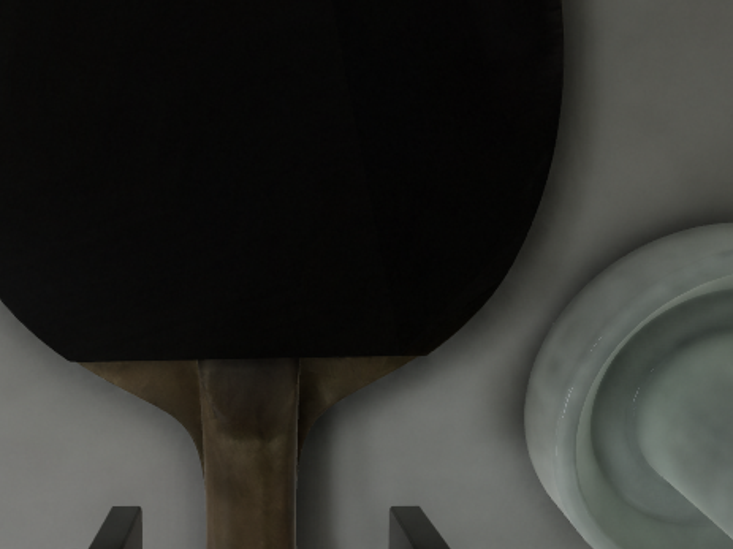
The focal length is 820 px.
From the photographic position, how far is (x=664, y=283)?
213mm

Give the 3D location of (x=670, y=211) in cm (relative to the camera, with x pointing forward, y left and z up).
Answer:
(23.3, -7.8, 1.6)

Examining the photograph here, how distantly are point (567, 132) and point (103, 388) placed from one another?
0.142m

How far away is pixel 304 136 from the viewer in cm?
20.1

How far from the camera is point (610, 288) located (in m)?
0.224

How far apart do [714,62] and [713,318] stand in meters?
0.066

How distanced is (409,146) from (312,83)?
0.028m

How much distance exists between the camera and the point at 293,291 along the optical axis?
0.210m

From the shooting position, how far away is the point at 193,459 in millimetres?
233

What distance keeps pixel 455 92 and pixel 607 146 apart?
0.153 feet

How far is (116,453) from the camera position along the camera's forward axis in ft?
0.750

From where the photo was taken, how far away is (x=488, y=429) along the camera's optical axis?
243mm

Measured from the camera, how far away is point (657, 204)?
232mm

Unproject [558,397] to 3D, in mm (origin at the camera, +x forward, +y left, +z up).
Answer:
(221, -48, -32)

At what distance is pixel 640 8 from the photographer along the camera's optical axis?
217mm

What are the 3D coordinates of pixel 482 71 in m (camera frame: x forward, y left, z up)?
(0.204, -0.026, 0.048)
